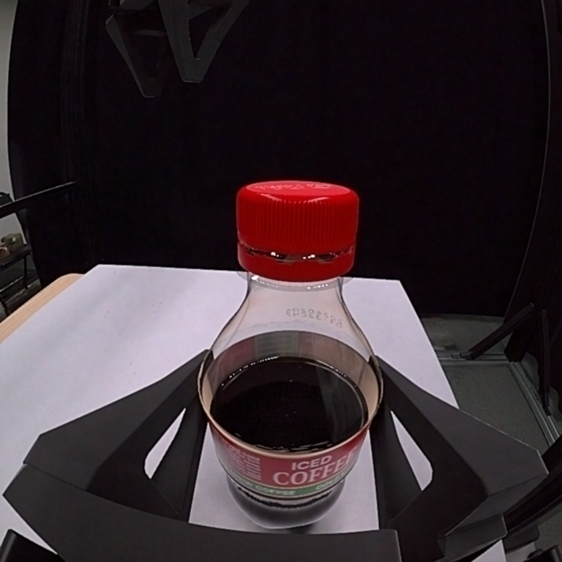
- How far does the red bottle cap at (309,207) lie from the point of view of this shot?
- roughly 5.6 centimeters
- How far into the scene is the point at (214,519), counting from the camera?
- roughly 12.5 centimeters
- Can you tell how far the point at (96,60) is from the camera?
- roughly 85.4 centimeters
- What distance separates the point at (429,271) from the camera?
- roughly 132.0 centimeters
- For this image, determine the depth of the point at (518,345).
- roughly 102.9 centimeters
- Depth comparison between the point at (112,308) and the point at (139,191): which is farther?
- the point at (139,191)
- Tell me how far into the scene the point at (121,129) sits, measured from the camera.
- roughly 103.5 centimeters
